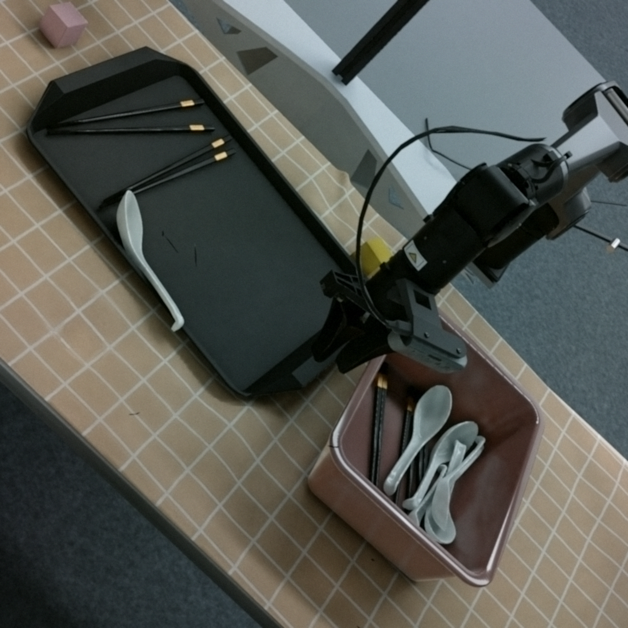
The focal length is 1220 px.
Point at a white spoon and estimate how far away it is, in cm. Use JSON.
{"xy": [428, 413], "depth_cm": 141.9}
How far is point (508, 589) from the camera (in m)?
1.374
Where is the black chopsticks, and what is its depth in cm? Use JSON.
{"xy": [376, 475], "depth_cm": 132.9}
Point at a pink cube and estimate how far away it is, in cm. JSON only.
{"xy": [68, 28], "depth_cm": 136.5}
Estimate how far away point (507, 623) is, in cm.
134.5
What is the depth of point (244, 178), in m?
1.460
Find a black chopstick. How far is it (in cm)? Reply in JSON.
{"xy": [373, 449], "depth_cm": 134.7}
